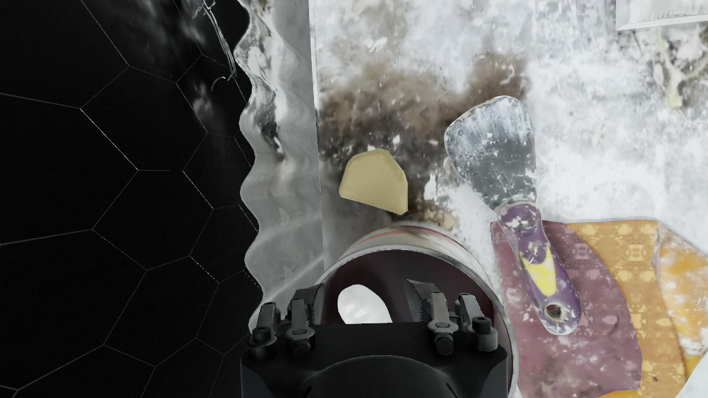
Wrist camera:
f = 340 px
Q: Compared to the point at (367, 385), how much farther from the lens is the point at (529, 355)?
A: I'd say 23.1 cm.
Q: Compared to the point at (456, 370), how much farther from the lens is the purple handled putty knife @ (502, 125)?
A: I'd say 18.3 cm.
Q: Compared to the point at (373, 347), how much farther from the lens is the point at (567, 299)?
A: I'd say 15.8 cm.
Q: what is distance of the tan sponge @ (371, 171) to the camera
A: Looks like 29.3 cm.
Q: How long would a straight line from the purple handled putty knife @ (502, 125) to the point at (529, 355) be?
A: The distance is about 21.0 cm.
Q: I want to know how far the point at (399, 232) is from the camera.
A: 30.2 cm, roughly.
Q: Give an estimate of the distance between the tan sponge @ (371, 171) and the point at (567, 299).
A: roughly 19.4 cm
